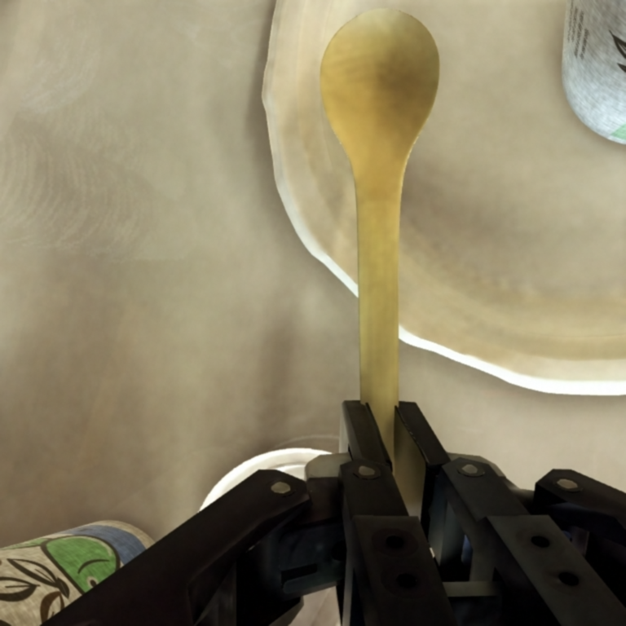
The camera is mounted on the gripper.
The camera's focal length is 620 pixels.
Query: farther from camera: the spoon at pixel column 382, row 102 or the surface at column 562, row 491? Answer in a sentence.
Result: Comparing how far the spoon at pixel column 382, row 102 and the surface at column 562, row 491 are from the camera, the farther is the spoon at pixel column 382, row 102.
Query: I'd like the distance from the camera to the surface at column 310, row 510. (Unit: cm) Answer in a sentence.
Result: The surface at column 310, row 510 has a depth from the camera of 12.2 centimetres.
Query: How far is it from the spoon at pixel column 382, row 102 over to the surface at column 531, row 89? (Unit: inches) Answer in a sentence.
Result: From the spoon at pixel column 382, row 102 to the surface at column 531, row 89 it is 2.9 inches.
